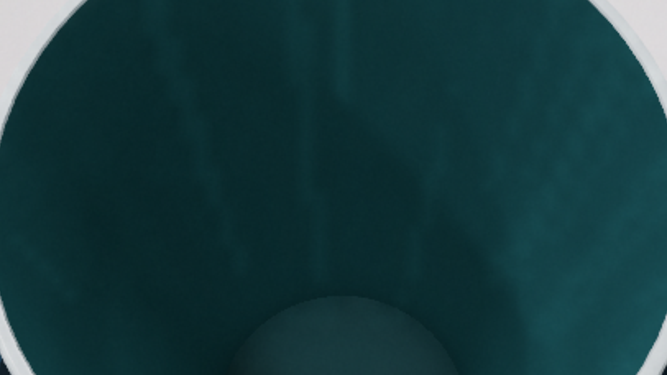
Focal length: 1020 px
1. Please tell me the depth of pixel (316, 303) as seen from the camera. [cm]
23.8
2. Can you tell how far pixel (240, 176) is from the camera in cm?
18.7
3. I'd like to know which is nearer the camera: pixel (488, 33) or pixel (653, 68).
pixel (653, 68)
4. how far away is pixel (81, 135) from the camera in this shot
[cm]
14.1
